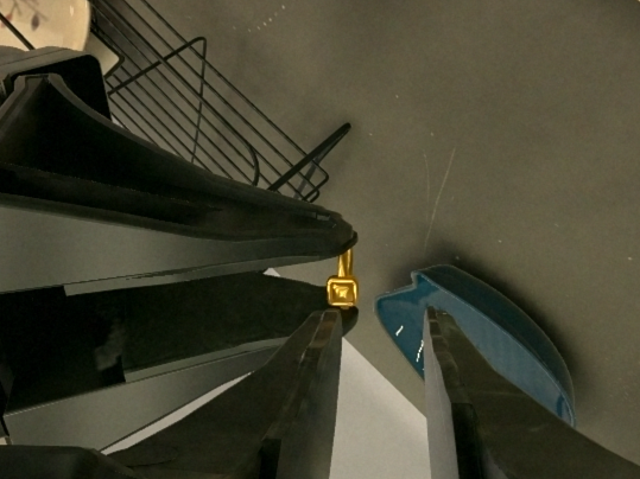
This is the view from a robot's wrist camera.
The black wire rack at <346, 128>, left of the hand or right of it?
left
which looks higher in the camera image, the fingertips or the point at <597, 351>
The fingertips.
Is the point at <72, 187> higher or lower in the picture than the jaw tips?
Higher.
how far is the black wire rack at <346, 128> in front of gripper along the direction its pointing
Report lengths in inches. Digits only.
8.7
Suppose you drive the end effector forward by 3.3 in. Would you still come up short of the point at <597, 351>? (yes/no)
Yes.
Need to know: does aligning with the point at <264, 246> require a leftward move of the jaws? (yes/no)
Yes.
